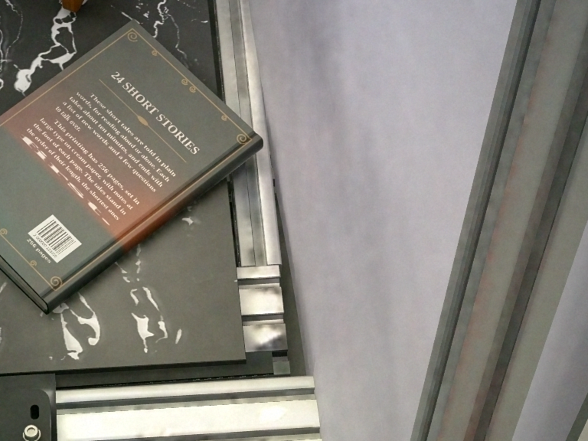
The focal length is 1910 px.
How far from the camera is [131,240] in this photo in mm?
1348

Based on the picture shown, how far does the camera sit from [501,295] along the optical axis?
621 mm

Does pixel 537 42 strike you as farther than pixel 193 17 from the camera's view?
No

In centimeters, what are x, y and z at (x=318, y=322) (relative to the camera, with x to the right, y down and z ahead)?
(1.6, 6.5, 121.9)

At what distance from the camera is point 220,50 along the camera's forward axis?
1.479m

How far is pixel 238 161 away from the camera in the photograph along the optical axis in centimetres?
139.2

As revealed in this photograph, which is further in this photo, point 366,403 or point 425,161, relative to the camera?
point 366,403

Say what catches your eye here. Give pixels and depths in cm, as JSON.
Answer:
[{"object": "dark green book", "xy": [135, 132], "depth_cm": 139.2}]

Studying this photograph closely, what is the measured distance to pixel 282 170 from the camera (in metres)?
1.378

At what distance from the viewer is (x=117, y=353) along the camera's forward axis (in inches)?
51.74

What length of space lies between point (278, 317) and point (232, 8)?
28.4 cm

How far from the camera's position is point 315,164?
43.60 inches

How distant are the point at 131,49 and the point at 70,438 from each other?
311 millimetres

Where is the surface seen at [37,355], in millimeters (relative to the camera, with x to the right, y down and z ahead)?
(-176, 93, 1310)

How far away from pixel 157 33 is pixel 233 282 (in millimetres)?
229

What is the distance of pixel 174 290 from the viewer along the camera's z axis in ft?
4.407

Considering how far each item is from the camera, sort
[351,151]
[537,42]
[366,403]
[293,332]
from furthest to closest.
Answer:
1. [293,332]
2. [366,403]
3. [351,151]
4. [537,42]

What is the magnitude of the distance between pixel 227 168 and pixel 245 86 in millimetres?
108
